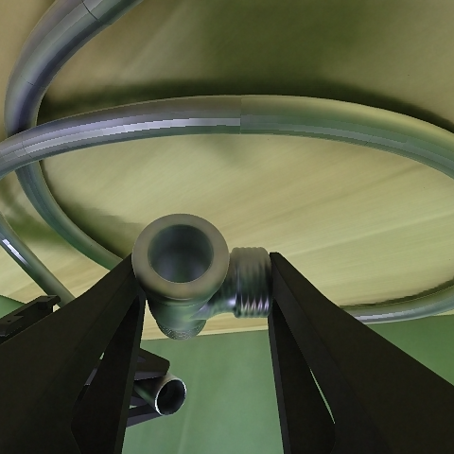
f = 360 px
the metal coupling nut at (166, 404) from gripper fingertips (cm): 15.6
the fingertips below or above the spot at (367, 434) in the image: above
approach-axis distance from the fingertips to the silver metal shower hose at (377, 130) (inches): 1.8
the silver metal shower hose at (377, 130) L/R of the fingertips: right
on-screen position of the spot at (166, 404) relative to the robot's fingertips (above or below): below
